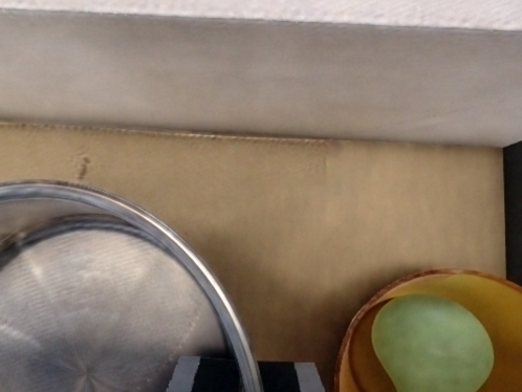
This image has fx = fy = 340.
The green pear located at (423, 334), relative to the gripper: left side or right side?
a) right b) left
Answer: a
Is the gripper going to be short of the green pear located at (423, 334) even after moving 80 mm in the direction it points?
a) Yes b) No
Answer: b
